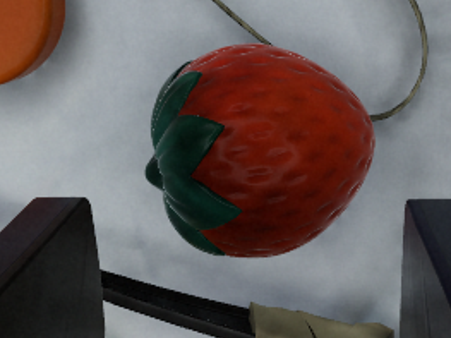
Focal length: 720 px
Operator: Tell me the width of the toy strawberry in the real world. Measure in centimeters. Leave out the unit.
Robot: 4.1
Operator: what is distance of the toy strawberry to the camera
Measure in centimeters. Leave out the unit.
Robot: 12.2
